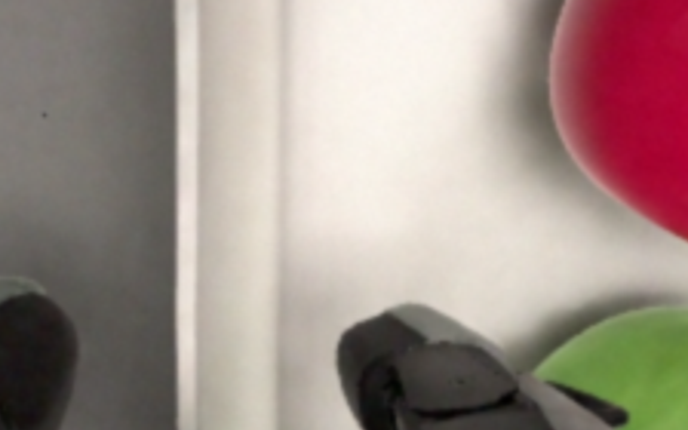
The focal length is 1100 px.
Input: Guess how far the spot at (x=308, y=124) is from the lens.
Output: 24 cm
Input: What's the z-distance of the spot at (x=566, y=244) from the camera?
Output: 26 cm
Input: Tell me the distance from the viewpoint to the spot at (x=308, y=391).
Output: 27 cm
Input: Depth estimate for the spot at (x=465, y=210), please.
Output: 25 cm
